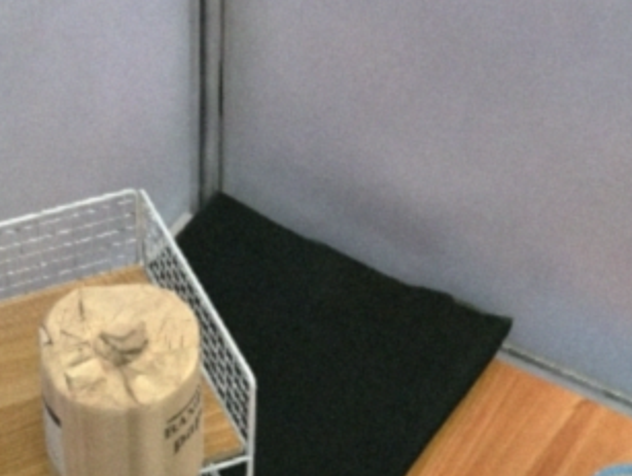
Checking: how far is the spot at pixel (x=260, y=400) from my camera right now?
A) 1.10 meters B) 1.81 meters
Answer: B
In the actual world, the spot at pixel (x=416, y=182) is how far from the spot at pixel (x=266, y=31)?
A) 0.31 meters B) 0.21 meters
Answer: B
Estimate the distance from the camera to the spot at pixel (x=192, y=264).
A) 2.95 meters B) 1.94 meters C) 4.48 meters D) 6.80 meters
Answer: B
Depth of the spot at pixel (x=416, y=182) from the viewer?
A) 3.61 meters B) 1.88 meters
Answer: B
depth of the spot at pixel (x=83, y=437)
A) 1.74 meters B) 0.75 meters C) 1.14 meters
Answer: C
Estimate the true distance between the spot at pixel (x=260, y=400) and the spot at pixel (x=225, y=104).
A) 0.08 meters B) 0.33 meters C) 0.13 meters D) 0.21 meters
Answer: B
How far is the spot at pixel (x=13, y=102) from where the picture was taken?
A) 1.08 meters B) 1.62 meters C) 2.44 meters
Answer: B
